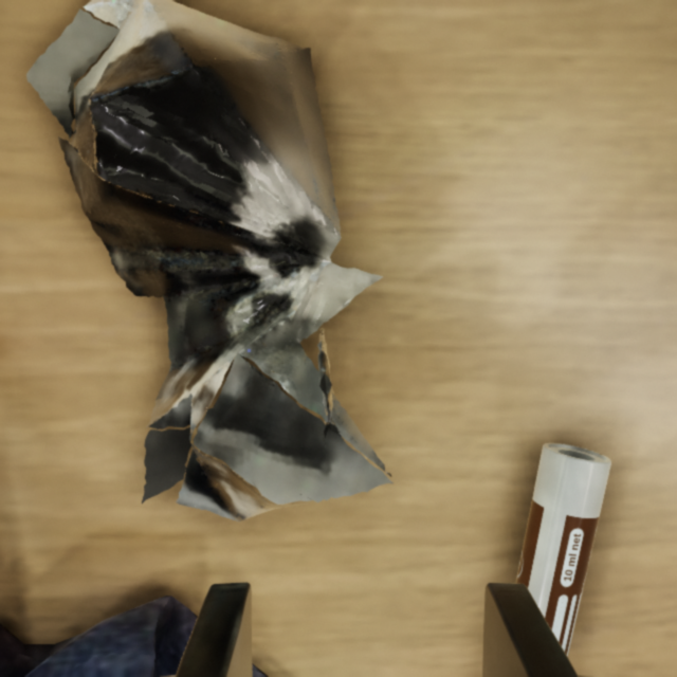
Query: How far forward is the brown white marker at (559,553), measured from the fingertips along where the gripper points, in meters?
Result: 0.057 meters
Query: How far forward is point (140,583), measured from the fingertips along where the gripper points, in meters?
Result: 0.072 meters
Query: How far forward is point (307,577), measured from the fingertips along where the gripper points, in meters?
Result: 0.073 meters
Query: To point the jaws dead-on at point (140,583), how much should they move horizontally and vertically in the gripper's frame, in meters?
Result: 0.063 meters to the left, 0.024 meters down
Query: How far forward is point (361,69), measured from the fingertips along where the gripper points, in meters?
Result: 0.074 meters
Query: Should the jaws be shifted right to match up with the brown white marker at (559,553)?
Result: yes
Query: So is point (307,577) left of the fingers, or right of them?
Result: left
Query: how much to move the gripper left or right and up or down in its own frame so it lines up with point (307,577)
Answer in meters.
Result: 0.015 meters to the left, 0.022 meters down
